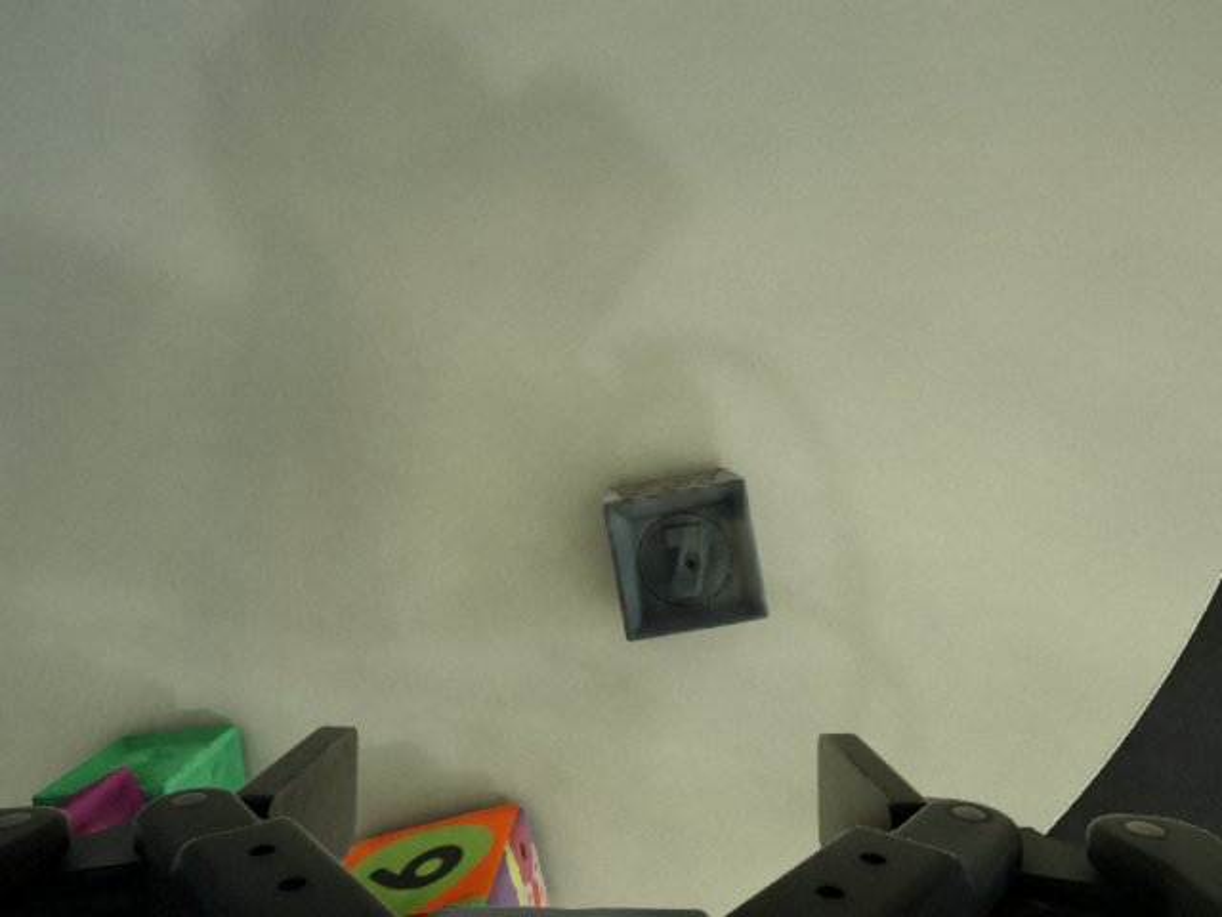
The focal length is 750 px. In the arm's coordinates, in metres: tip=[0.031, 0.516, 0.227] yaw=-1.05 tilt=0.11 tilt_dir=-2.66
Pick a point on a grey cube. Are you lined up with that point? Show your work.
Grey cube: at (682, 526)
Going straight down, the gripper lands at: (601, 567)
Gap right in the picture ≈ 0.032 m
Gap up in the picture ≈ 0.027 m
Picture right, in the arm's axes = (cos(yaw), sin(yaw)) = (cos(-1.05), sin(-1.05)) = (0.498, -0.867)
Picture up, in the arm's axes = (-sin(yaw), cos(yaw)) = (0.867, 0.498)
Move = gap right · picture right + gap up · picture up = 0.032 · (0.498, -0.867) + 0.027 · (0.867, 0.498) = (0.039, -0.014) m
New position = tip + move = (0.031, 0.516) + (0.039, -0.014) = (0.070, 0.502) m
Length of the move = √(0.039² + (-0.014)²) = 0.041 m
Lined up (within 0.02 m)? 0.041 ≥ 0.02, so no
